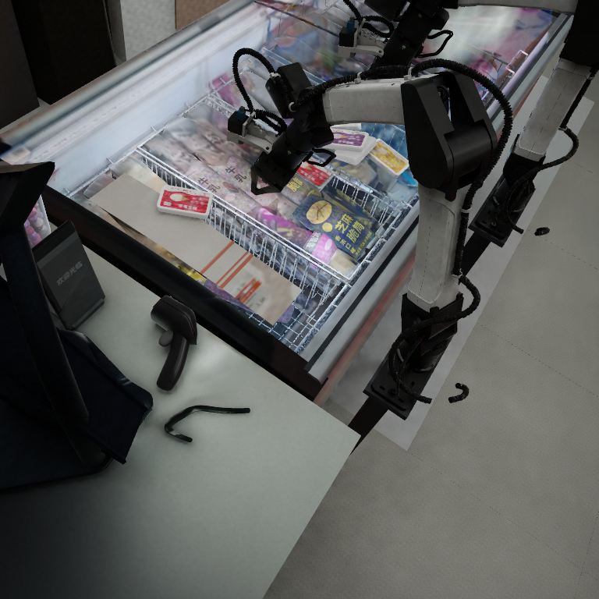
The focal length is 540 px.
the spot at pixel [571, 579] or the black strap seen at [168, 426] nearer to camera -> black strap seen at [168, 426]
Camera-to-black handheld barcode scanner seen at [183, 327] range? (Unit: feet) Just the number. -> 2.7
The spot at pixel [420, 142] is how far from the camera? (Unit: feet) Just the number. -> 2.1
How far off is the spot at pixel [10, 413] from whoever took this picture? (Unit: feet) Just the number. -> 2.5
Would you say the spot at pixel [539, 275] sits under 10 feet away from the camera? -> Yes.
